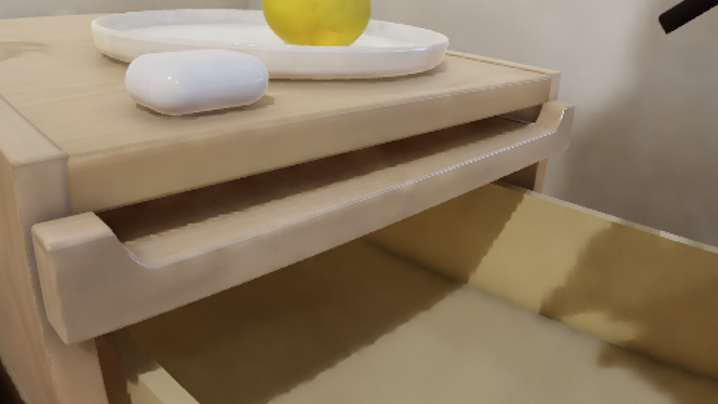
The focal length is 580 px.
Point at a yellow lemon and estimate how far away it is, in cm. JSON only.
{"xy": [317, 6], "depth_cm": 33.6}
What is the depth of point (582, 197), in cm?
56.9
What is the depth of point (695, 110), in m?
0.487
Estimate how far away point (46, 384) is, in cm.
17.9
